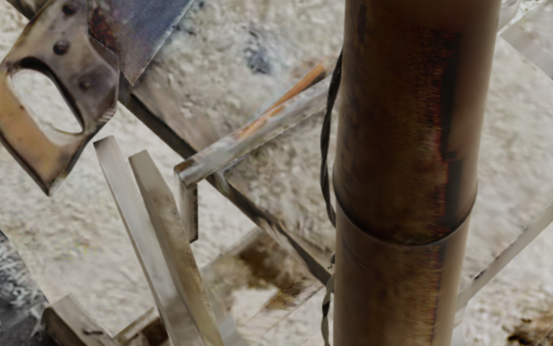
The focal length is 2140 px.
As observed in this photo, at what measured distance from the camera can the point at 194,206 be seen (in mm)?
1726

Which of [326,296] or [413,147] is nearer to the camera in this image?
[413,147]

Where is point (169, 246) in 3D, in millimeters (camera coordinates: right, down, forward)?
(-77, 53, 1557)

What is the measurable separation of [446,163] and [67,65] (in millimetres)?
640

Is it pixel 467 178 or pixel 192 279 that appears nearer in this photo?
pixel 467 178

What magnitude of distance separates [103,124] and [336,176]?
0.522m

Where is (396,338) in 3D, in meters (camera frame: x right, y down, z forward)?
(0.076, 0.105, 1.365)

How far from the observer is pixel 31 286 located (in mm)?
1691

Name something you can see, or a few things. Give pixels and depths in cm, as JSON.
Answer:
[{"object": "hand saw", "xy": [86, 70], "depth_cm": 175.0}, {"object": "wooden batten", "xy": [78, 343], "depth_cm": 164.0}]

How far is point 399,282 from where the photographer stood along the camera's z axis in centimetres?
129.4

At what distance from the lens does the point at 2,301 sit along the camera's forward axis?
168.4 cm

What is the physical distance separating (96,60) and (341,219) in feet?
1.723

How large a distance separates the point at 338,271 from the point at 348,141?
0.179 meters

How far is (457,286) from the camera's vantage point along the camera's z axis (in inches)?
53.29

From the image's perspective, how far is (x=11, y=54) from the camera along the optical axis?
5.754 ft

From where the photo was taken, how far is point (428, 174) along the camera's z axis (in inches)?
46.40

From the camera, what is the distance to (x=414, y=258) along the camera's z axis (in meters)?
1.264

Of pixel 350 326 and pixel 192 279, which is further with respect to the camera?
pixel 192 279
